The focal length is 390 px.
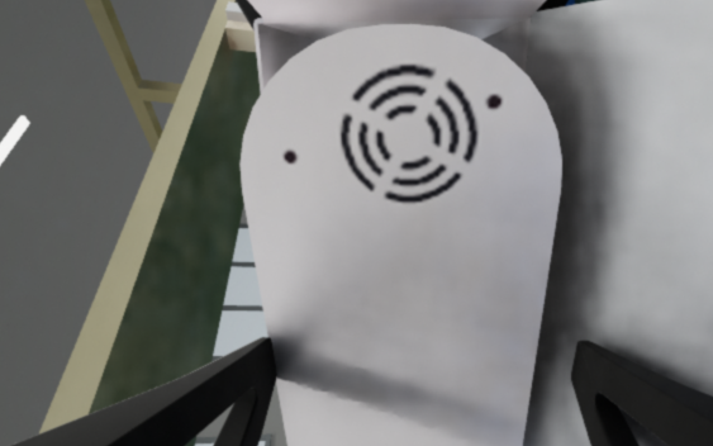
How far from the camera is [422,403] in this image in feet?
0.387

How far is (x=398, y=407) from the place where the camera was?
12.0 cm

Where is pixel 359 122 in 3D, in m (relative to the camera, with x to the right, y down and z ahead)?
(0.001, -0.023, 0.091)

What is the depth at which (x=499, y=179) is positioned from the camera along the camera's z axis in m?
0.091

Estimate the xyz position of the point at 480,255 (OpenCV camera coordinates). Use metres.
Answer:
(0.033, 0.009, 0.098)

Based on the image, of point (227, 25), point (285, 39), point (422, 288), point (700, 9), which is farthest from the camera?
point (227, 25)

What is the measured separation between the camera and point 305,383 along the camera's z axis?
0.397ft

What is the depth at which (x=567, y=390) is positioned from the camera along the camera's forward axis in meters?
0.119

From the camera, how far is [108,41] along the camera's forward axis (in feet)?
2.440

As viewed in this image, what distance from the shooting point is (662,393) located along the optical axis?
67 millimetres

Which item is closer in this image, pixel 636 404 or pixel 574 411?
pixel 636 404

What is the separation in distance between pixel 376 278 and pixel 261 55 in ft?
0.255

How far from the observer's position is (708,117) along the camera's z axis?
7.2cm

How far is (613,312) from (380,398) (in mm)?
72

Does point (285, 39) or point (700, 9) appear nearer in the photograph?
point (700, 9)

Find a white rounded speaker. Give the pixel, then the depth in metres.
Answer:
(395, 399), 0.119 metres
